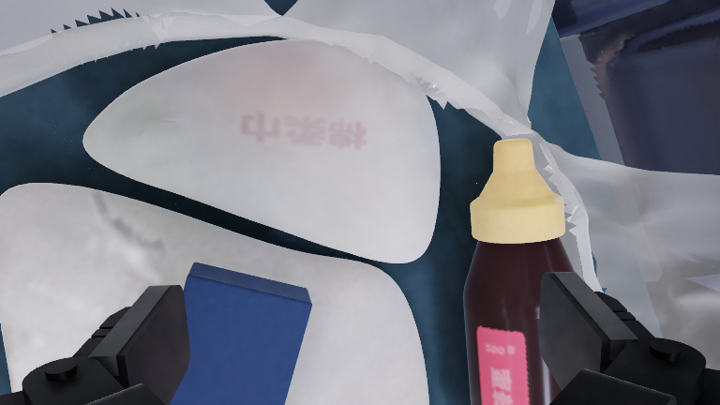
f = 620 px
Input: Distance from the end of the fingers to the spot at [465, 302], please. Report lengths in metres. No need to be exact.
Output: 0.15 m
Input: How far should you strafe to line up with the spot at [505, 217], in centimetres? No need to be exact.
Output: Right 6 cm
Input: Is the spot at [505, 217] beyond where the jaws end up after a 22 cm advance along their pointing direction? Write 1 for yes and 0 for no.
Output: 0
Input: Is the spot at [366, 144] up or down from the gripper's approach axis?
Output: Up
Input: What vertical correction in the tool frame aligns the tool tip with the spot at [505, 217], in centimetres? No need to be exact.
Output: Down 1 cm
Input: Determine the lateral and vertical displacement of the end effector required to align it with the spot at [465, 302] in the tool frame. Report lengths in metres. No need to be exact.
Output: Right 0.05 m and down 0.06 m
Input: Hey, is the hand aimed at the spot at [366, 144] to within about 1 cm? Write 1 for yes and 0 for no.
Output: 0
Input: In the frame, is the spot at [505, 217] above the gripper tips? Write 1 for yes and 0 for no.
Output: 1
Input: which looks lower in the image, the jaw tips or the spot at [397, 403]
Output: The spot at [397, 403]
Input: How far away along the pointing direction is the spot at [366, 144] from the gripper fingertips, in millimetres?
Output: 120 mm
